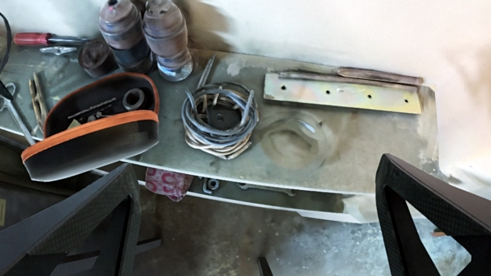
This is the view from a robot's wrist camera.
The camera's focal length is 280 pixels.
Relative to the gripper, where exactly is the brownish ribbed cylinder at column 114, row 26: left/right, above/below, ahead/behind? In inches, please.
Approximately 6.0 in left, 0.3 in up and 8.8 in forward.
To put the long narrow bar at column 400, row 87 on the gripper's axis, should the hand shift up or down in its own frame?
In the gripper frame, pointing straight at the long narrow bar at column 400, row 87 requires the gripper to move down.
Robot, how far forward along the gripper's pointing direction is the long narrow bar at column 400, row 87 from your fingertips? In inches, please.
That'd be 10.2 in.
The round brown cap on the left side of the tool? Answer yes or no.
yes
